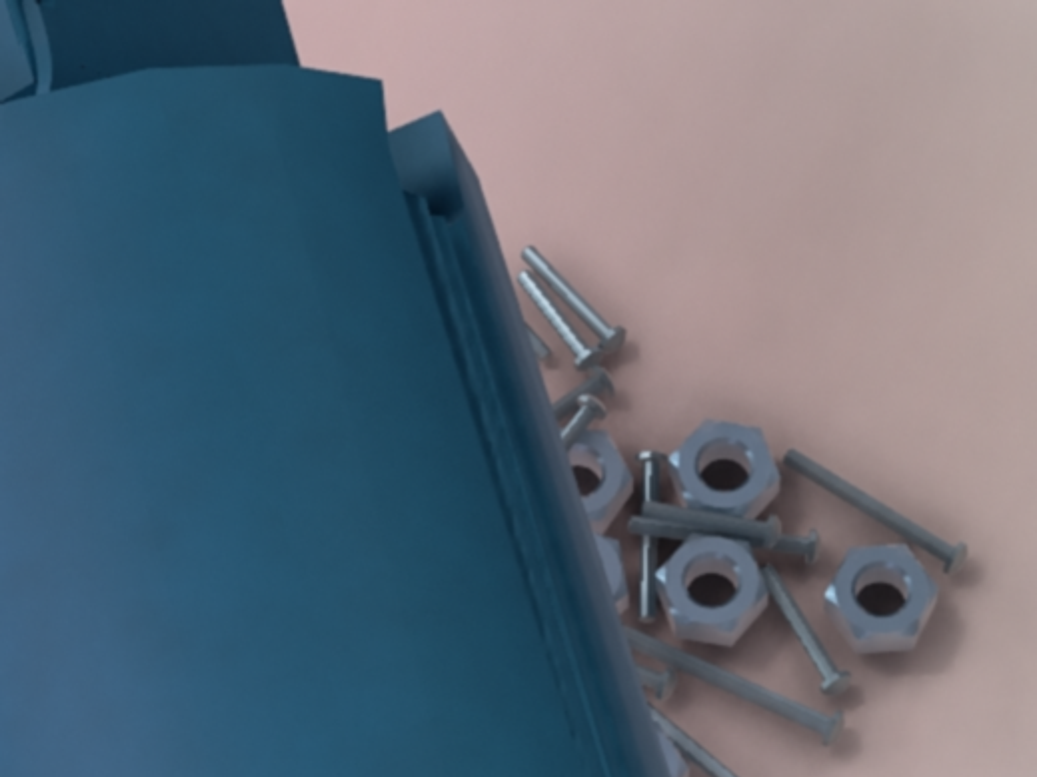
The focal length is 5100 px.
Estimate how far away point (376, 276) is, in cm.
41.0
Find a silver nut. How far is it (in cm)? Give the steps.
Pixel: (672, 584)
Opposite edges: (655, 580), (766, 598)
Size in pixels = sqrt((766 - 655)^2 + (598 - 580)^2) = 112 px
Real size: about 2.0 cm
Distance = focal length * real size / size in pixels = 5100 * 2.0 / 112 = 91.1 cm
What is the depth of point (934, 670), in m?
0.920
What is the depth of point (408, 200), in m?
0.420
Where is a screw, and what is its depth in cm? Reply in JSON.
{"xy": [814, 544], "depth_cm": 92.2}
